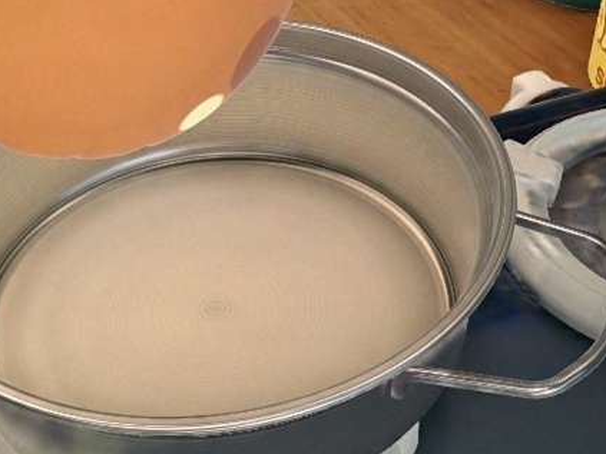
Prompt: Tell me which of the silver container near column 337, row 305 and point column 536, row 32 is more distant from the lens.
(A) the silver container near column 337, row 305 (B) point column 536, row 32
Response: B

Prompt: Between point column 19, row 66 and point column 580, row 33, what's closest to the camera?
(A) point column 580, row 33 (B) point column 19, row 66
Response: B

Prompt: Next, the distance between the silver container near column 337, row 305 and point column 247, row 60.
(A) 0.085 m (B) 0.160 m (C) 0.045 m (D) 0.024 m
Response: A

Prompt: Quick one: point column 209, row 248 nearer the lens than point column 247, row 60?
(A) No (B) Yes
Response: A

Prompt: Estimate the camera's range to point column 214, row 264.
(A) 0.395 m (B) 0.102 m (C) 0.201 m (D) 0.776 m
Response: C

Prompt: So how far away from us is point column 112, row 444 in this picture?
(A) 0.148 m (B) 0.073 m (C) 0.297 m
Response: A

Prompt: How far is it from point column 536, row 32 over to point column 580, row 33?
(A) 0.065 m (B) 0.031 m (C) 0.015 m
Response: C

